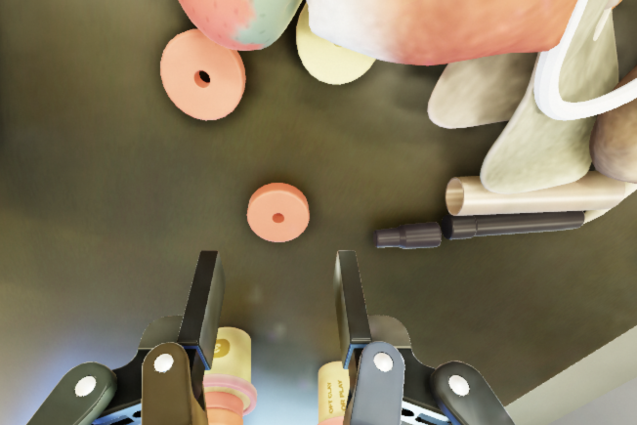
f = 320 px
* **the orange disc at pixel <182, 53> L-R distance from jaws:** left: 4.2 centimetres
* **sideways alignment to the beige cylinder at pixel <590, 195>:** right: 16.4 centimetres
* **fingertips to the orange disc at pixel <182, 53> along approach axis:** 6.8 centimetres
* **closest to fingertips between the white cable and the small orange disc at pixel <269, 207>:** the small orange disc
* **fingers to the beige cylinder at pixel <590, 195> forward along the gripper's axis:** 5.0 centimetres
